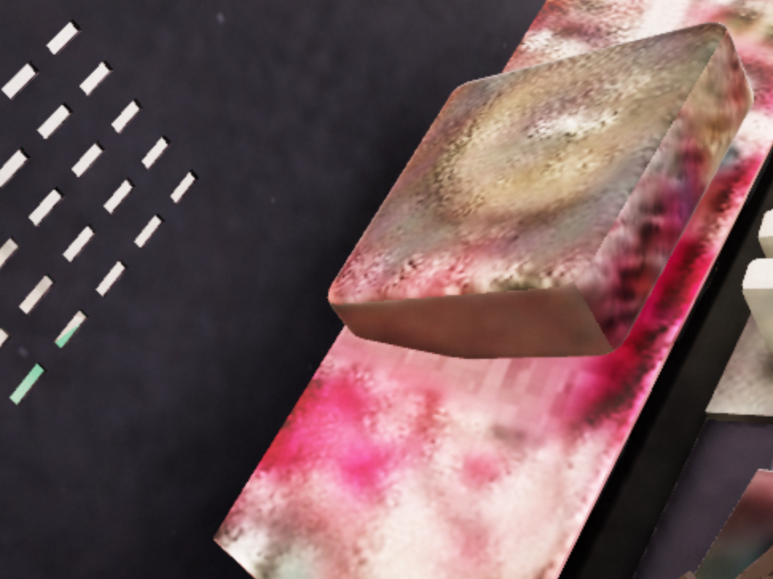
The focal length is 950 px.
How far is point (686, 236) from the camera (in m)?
0.150
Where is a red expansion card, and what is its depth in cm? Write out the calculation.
Location: (611, 150)
Endpoints: (370, 224), (717, 385)
Size in the image = sqrt((717 - 370)**2 + (385 - 224)**2) = 383 px
Real size ~ 6.0 cm
Distance from the camera = focal length * real size / size in the image = 950 * 6.0 / 383 = 14.9 cm
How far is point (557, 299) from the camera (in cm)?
12.7
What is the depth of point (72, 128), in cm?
15.1
